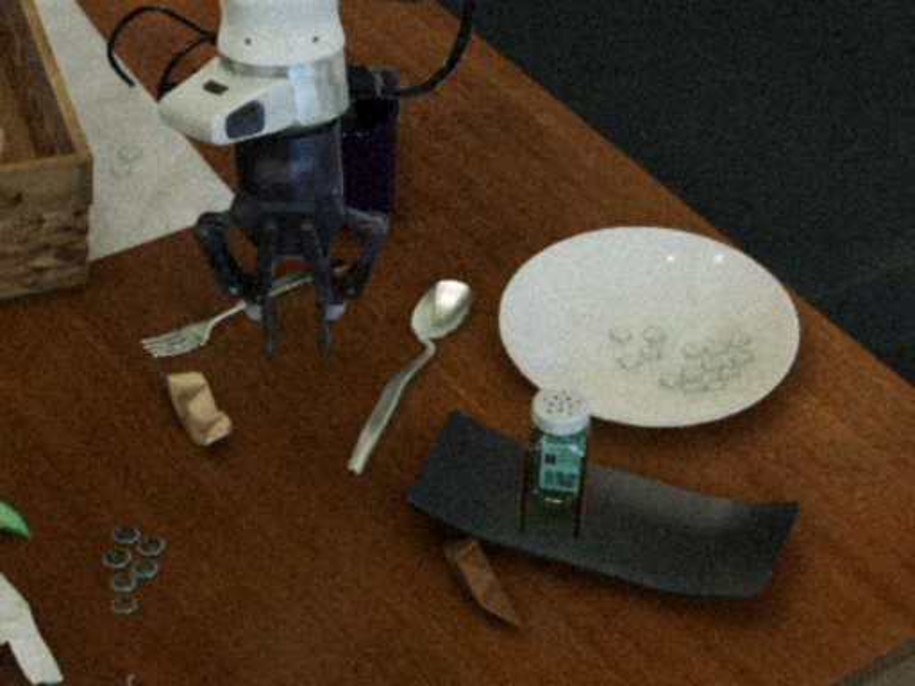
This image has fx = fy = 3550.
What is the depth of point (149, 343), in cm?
259.6
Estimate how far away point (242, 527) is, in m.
2.454
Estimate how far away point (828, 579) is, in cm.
243.2
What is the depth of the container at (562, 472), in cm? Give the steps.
True span ≈ 4.4 cm
Edges: (523, 473), (587, 479)
Apparent span = sqrt((587 - 523)^2 + (479 - 473)^2) = 64 px
Depth = focal length * true span / apparent span = 3550 * 4.4 / 64 = 244.1 cm
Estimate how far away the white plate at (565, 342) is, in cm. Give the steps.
True span ≈ 21.9 cm
Edges: (499, 326), (798, 326)
Apparent span = 798 - 499 = 299 px
Depth = focal length * true span / apparent span = 3550 * 21.9 / 299 = 260.0 cm
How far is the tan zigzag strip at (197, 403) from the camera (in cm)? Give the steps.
True span ≈ 2.7 cm
Edges: (178, 415), (210, 396)
Apparent span = sqrt((210 - 178)^2 + (415 - 396)^2) = 37 px
Depth = focal length * true span / apparent span = 3550 * 2.7 / 37 = 259.1 cm
